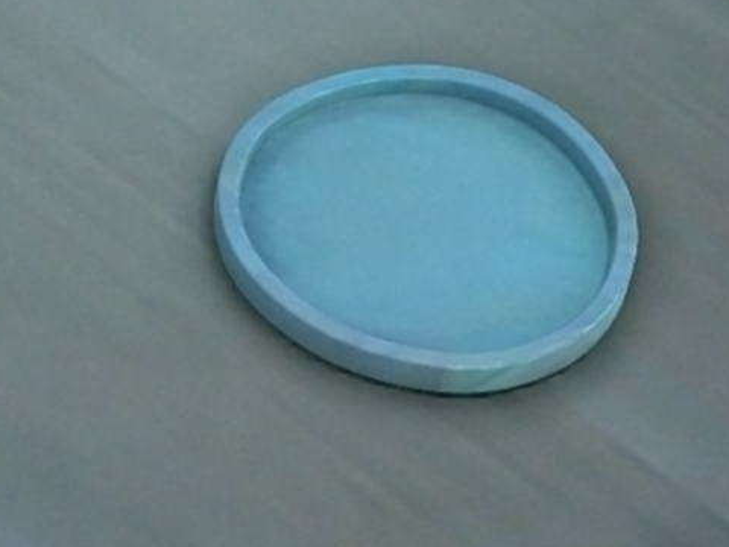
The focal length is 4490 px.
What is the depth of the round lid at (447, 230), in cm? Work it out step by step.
True size ≈ 6.9 cm
Edges: (218, 173), (630, 276)
Size in pixels = √((630 - 218)² + (276 - 173)²) = 425 px
Depth = focal length · true size / size in pixels = 4490 · 6.9 / 425 = 72.9 cm
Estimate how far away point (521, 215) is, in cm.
74.1
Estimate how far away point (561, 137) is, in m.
0.753
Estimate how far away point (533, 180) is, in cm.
74.7
